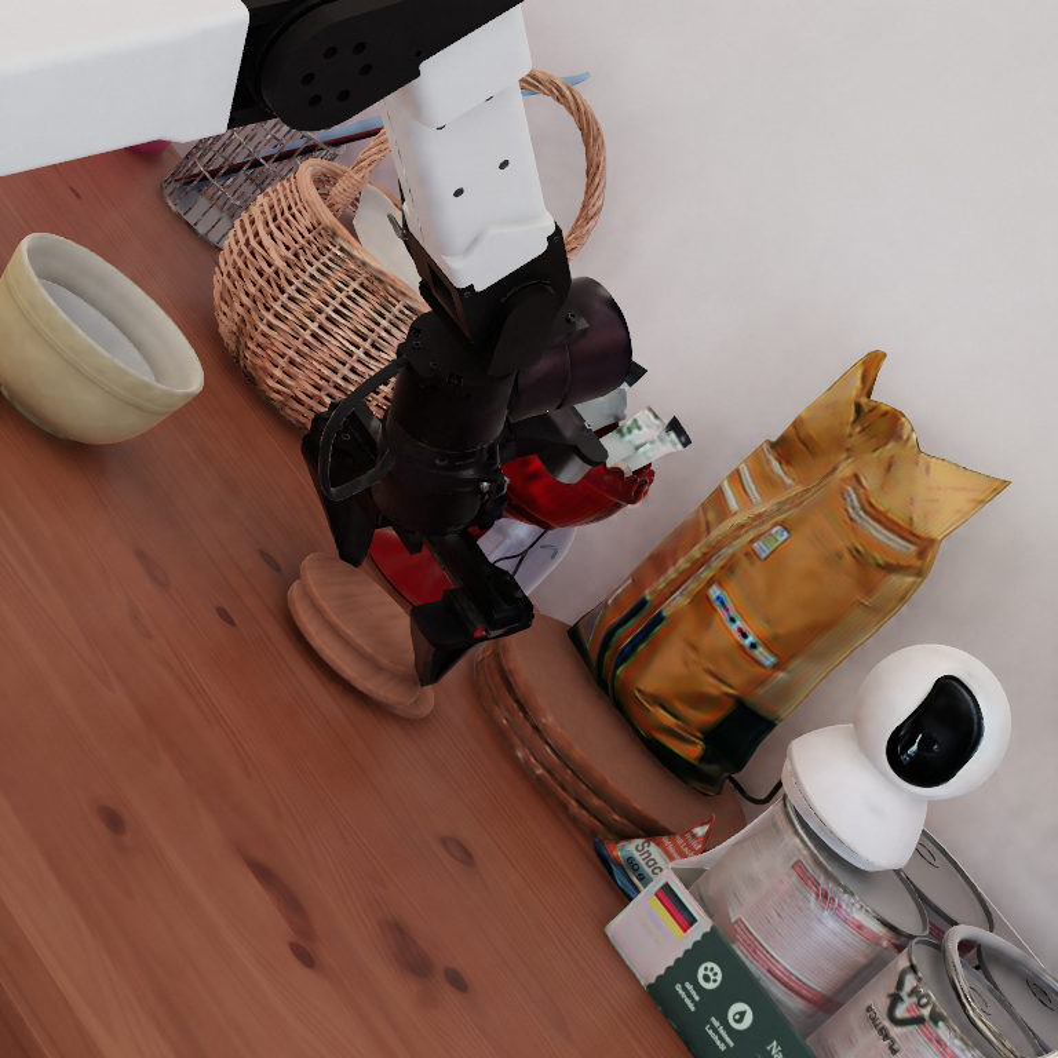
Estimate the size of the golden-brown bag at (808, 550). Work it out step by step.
Actual size ≈ 23.1 cm
Endpoints: (630, 725), (918, 444)
Size in pixels = √((918 - 630)² + (725 - 444)²) = 402 px
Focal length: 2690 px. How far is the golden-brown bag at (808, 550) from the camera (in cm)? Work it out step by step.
Depth = focal length × actual size / size in pixels = 2690 × 23.1 / 402 = 154.6 cm
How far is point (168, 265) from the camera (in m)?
1.692
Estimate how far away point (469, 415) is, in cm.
131.4
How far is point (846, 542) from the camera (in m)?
1.502
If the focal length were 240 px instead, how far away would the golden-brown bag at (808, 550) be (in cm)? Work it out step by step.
Depth = focal length × actual size / size in pixels = 240 × 23.1 / 402 = 13.8 cm
